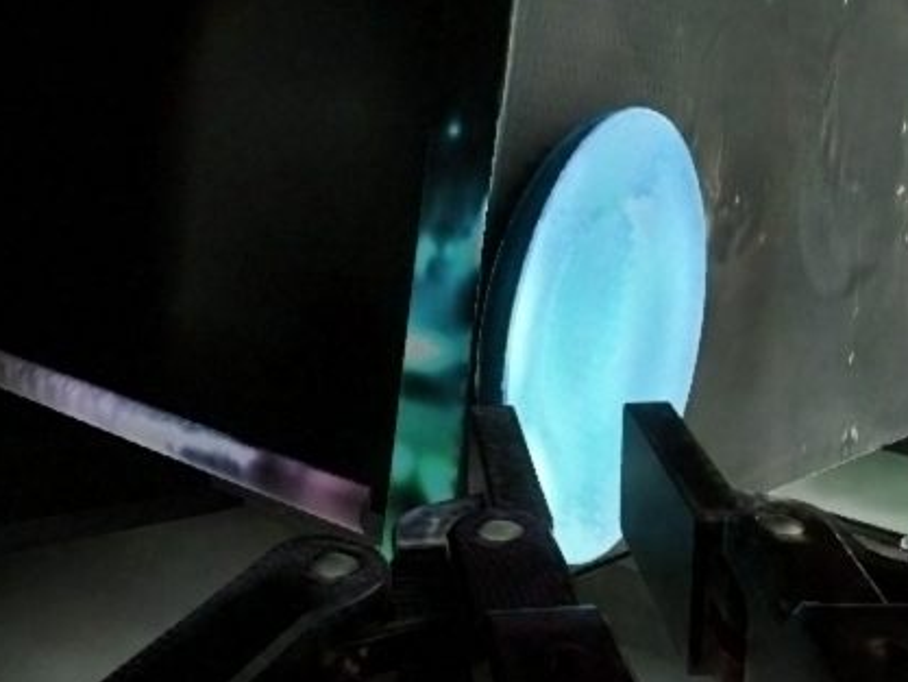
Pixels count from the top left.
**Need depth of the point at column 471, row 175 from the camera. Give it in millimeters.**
232 mm or so.

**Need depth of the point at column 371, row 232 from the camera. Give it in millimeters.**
253 mm or so.

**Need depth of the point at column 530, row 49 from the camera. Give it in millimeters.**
233 mm or so.

